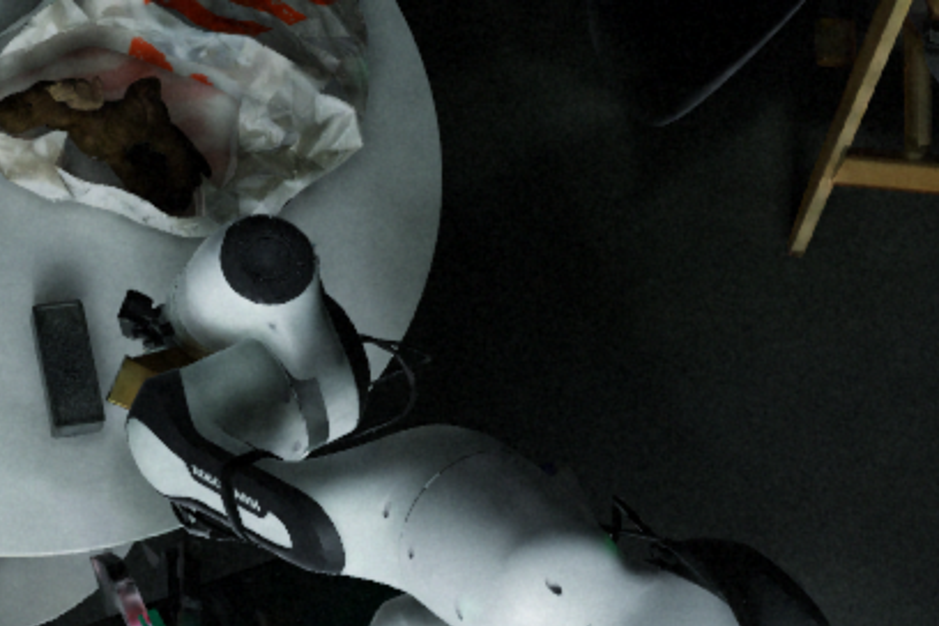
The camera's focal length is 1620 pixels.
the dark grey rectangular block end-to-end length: 13 centimeters
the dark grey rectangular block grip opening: 5 centimeters
